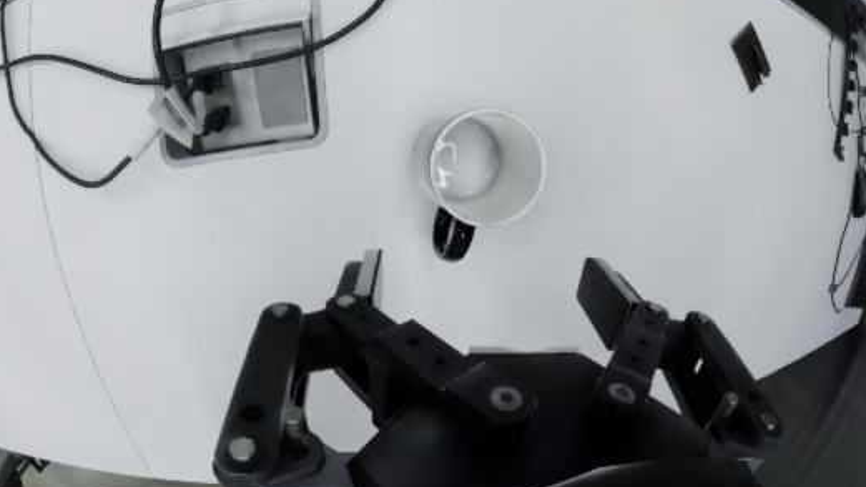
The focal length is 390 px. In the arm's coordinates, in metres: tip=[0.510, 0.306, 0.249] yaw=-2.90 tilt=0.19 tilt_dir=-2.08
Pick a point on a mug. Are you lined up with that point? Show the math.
Mug: at (496, 165)
Where the gripper would land: (418, 189)
Error right in the image ≈ 0.068 m
Error up in the image ≈ 0.026 m
Image right, in the arm's axes = (cos(yaw), sin(yaw)) = (cos(-2.90), sin(-2.90)) = (-0.971, -0.239)
Image up, in the arm's axes = (-sin(yaw), cos(yaw)) = (0.239, -0.971)
Move = error right · image right + error up · image up = 0.068 · (-0.971, -0.239) + 0.026 · (0.239, -0.971) = (-0.060, -0.041) m
Target = tip + move = (0.510, 0.306) + (-0.060, -0.041) = (0.450, 0.265) m
Length of the move = √((-0.060)² + (-0.041)²) = 0.073 m
Lined up (within 0.02 m)? 0.073 ≥ 0.02, so no
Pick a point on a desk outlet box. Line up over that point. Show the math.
Desk outlet box: at (172, 63)
Where the gripper would land: (418, 189)
Error right in the image ≈ -0.234 m
Error up in the image ≈ 0.128 m
Image right, in the arm's axes = (cos(yaw), sin(yaw)) = (cos(-2.90), sin(-2.90)) = (-0.971, -0.239)
Image up, in the arm's axes = (-sin(yaw), cos(yaw)) = (0.239, -0.971)
Move = error right · image right + error up · image up = -0.234 · (-0.971, -0.239) + 0.128 · (0.239, -0.971) = (0.258, -0.068) m
Target = tip + move = (0.510, 0.306) + (0.258, -0.068) = (0.768, 0.238) m
Length of the move = √(0.258² + (-0.068)²) = 0.267 m
Lined up to begin with (within 0.02 m)? 0.267 ≥ 0.02, so no
